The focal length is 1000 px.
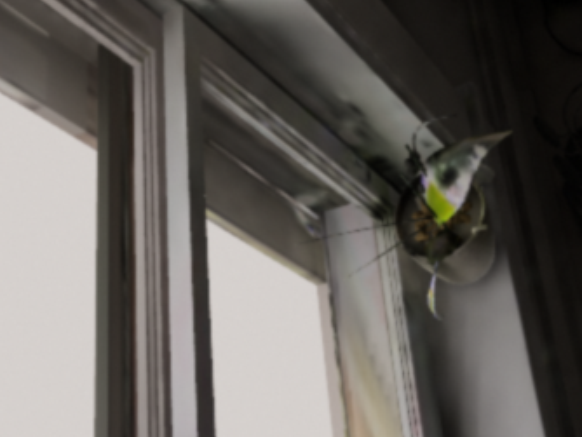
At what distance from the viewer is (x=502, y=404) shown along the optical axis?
1.035 meters

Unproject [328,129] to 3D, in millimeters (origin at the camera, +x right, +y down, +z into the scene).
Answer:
(38, -90, 1003)

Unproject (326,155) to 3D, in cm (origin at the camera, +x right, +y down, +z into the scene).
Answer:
(3.5, -6.2, 98.2)

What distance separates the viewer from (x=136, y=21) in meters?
0.772

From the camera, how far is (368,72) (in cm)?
92.1

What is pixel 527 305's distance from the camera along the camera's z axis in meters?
1.131

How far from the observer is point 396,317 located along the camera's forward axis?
1.059 m

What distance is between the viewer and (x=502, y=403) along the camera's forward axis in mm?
1036

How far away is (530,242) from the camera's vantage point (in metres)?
1.258

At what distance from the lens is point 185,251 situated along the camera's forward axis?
2.318 feet

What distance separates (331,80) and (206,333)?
32.8cm

